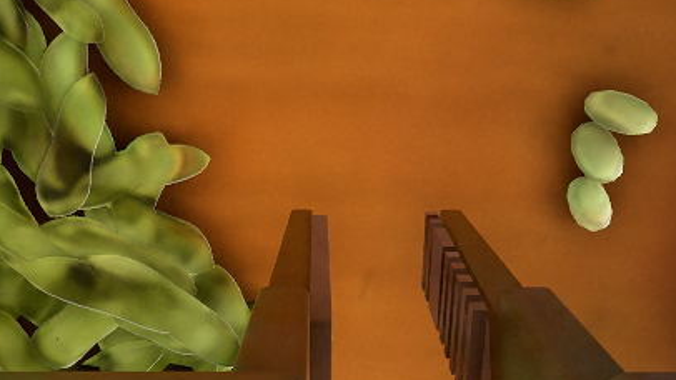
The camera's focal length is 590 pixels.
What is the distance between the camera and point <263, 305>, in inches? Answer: It's roughly 2.8 inches from the lens.
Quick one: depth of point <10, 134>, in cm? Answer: I'd estimate 13.1 centimetres.
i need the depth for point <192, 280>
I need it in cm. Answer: Its depth is about 14.9 centimetres.
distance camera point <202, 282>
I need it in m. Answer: Somewhere near 0.151 metres.
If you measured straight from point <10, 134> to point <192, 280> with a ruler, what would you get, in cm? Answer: Looks like 5.4 centimetres.
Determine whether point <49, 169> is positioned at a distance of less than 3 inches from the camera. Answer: no
